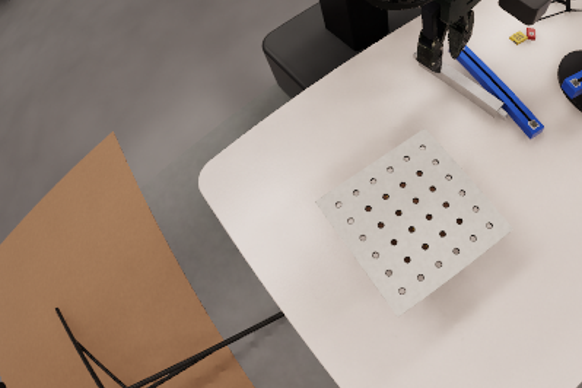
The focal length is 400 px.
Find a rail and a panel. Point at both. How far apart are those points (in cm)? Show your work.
Rail: at (527, 120), depth ≈ 54.7 cm
Panel: at (454, 237), depth ≈ 44.1 cm
Offset across the image ≈ 22.5 cm
Depth offset = 54.7 − 44.1 = 10.6 cm
Distance = √(offset across the image² + depth offset²) = √(22.5² + 10.6²) = 24.9 cm
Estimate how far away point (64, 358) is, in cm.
135.4
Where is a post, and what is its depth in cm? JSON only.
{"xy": [470, 86], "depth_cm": 57.4}
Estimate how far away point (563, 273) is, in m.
0.484
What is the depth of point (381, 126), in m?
0.593
